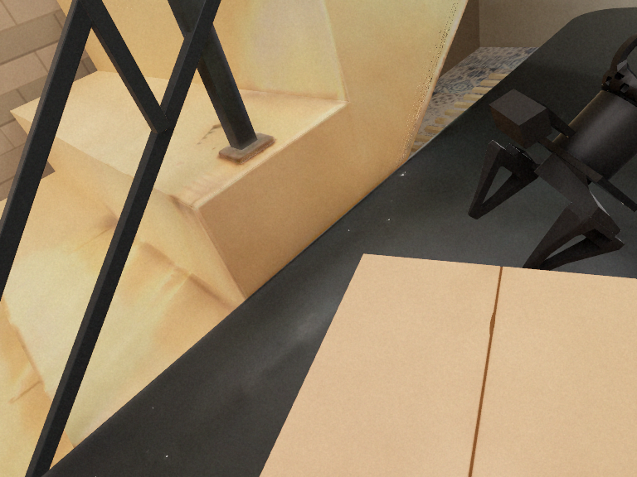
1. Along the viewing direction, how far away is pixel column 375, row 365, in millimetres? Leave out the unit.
295
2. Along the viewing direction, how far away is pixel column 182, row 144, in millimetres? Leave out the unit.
711
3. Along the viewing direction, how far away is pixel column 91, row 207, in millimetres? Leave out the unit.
1154
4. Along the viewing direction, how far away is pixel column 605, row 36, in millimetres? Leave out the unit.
1019
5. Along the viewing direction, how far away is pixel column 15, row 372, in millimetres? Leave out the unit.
1064
